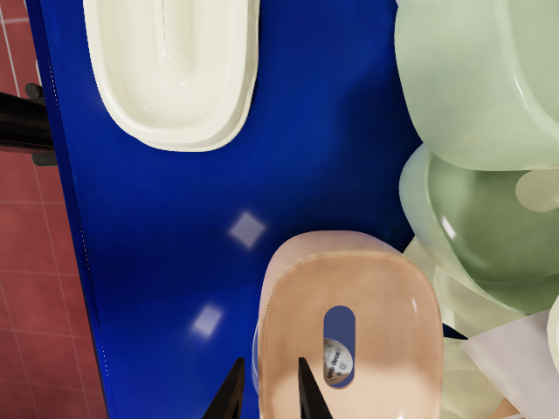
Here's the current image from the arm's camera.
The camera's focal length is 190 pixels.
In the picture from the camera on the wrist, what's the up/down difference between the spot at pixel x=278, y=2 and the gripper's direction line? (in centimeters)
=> 19 up
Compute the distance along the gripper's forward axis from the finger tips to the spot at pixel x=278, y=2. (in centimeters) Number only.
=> 5
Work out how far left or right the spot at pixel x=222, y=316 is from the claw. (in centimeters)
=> 4 left
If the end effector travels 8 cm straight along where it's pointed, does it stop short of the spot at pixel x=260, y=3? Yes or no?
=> No
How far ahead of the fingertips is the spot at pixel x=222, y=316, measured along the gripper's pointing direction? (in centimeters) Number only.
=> 5
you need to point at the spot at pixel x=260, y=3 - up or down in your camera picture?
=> up
